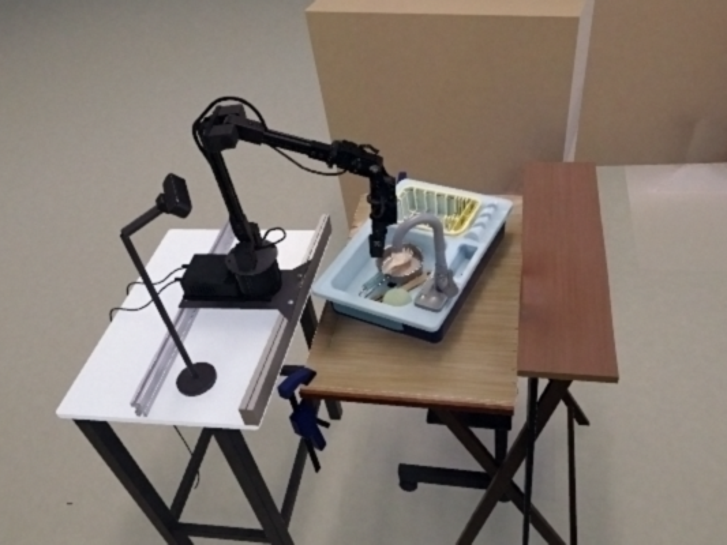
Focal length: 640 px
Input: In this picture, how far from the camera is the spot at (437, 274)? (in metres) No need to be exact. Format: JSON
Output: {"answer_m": 1.1}
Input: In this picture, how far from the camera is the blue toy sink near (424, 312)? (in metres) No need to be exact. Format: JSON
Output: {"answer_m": 1.1}
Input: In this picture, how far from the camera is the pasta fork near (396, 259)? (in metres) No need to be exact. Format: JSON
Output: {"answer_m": 1.3}
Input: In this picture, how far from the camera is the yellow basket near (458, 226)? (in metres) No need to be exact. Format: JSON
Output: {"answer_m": 1.3}
